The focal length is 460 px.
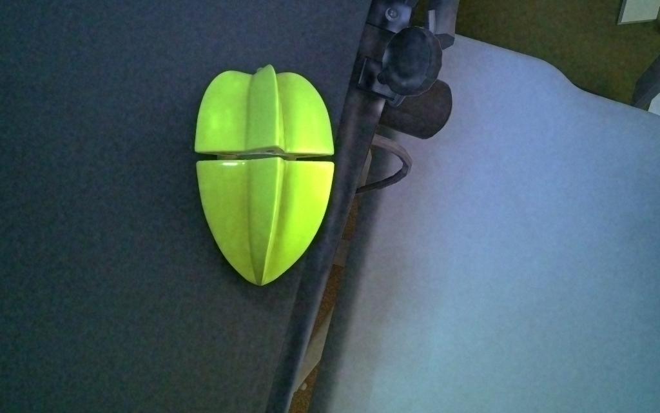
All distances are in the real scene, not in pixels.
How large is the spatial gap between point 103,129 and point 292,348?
0.376ft

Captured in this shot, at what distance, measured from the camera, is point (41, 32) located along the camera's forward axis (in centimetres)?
17.6

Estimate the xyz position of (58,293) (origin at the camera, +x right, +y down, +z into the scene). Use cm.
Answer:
(-10.0, 3.2, 16.9)

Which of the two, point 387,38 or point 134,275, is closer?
point 134,275

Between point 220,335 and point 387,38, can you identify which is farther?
point 387,38

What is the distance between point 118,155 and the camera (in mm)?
179

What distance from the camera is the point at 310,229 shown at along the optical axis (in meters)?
0.17

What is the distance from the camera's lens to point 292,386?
187 millimetres

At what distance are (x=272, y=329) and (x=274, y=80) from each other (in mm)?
98

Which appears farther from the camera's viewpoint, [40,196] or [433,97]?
[433,97]

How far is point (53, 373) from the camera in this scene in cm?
16.6

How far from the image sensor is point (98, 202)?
0.18 metres

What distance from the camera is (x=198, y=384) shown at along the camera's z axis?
178mm

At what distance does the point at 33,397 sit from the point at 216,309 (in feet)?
0.23

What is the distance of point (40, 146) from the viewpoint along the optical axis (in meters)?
0.17

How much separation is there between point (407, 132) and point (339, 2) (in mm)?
79

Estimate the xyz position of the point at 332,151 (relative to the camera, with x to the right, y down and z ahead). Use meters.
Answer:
(0.001, -0.020, 0.169)

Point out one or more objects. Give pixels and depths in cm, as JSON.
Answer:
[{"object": "green toy star fruit", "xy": [241, 132], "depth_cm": 15.8}]
